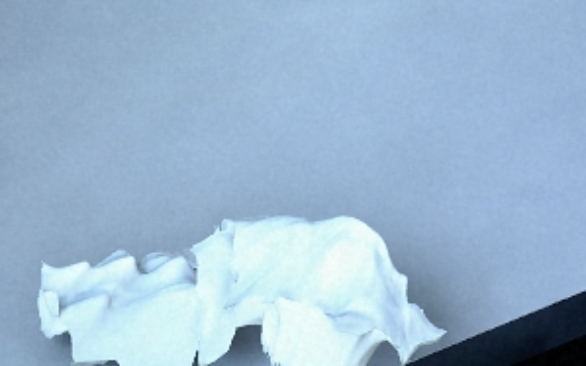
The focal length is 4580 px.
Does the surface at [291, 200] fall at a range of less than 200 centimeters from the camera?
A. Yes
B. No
A

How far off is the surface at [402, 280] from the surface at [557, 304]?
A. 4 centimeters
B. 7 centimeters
B

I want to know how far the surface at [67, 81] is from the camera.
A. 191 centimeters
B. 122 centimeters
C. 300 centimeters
B

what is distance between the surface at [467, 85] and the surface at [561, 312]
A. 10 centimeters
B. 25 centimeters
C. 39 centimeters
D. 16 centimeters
A

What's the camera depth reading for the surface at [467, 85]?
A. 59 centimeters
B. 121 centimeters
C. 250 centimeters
B

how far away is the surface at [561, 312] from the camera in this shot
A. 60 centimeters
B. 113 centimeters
B

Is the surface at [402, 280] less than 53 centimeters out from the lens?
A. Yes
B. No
B

